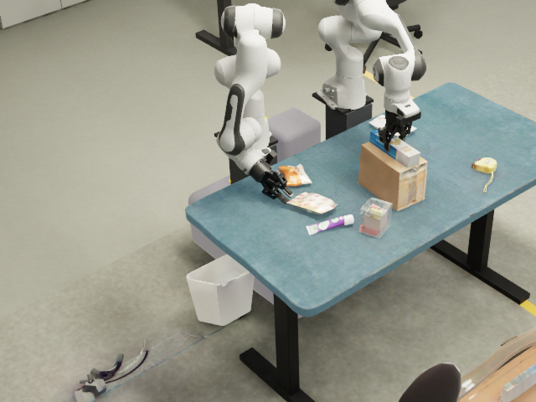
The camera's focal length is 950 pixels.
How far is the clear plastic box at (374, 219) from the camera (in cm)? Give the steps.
True size ≈ 12.7 cm
Opposite edges: (370, 235), (380, 199)
Size in pixels = √((380 - 370)² + (235 - 199)²) = 37 px
Distance = focal length × true size / size in pixels = 950 × 12.7 / 37 = 326.1 cm
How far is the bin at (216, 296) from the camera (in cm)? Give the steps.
True size ≈ 27.8 cm
Opposite edges: (208, 263), (236, 319)
Size in pixels = √((236 - 208)² + (319 - 263)²) = 63 px
Distance = focal length × true size / size in pixels = 950 × 27.8 / 63 = 419.2 cm
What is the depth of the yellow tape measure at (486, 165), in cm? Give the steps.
True size ≈ 7.3 cm
Opposite edges: (477, 161), (495, 169)
Size in pixels = √((495 - 477)² + (169 - 161)²) = 20 px
Distance = focal length × true size / size in pixels = 950 × 7.3 / 20 = 346.8 cm
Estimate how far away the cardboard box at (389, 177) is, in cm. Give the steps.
True size ≈ 25.5 cm
Opposite edges: (359, 169), (425, 188)
Size in pixels = √((425 - 359)² + (188 - 169)²) = 69 px
Distance = focal length × true size / size in pixels = 950 × 25.5 / 69 = 351.1 cm
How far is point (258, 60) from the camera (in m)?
3.222
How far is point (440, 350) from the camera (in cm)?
387.4
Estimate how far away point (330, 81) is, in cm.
398.7
